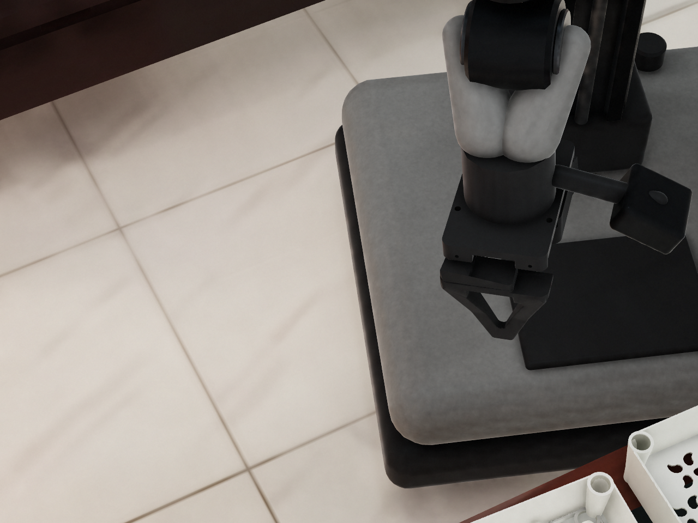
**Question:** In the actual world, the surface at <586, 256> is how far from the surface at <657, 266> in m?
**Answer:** 0.07 m or so.

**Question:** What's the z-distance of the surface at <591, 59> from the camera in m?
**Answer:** The surface at <591, 59> sits about 1.51 m away.

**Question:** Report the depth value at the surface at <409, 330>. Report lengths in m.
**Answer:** Around 1.54 m.

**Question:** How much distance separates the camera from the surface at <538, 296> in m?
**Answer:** That's 0.92 m.

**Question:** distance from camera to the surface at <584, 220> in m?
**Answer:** The surface at <584, 220> sits about 1.62 m away.

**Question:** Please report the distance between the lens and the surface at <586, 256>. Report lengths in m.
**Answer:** 1.58 m, roughly.

